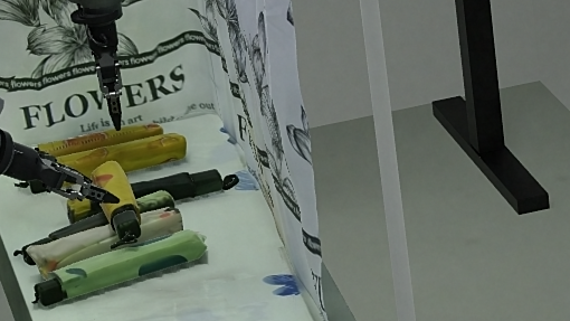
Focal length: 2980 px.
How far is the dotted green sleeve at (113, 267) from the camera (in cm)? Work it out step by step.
Actual span: about 23.9 cm
Opposite edges: (60, 284), (205, 239)
Span in the image = sqrt((205 - 60)^2 + (284 - 239)^2) = 152 px
Depth = focal length * actual span / span in the image = 2980 * 23.9 / 152 = 468.6 cm
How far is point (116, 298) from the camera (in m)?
4.437
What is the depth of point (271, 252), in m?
4.510
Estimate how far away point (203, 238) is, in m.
4.536
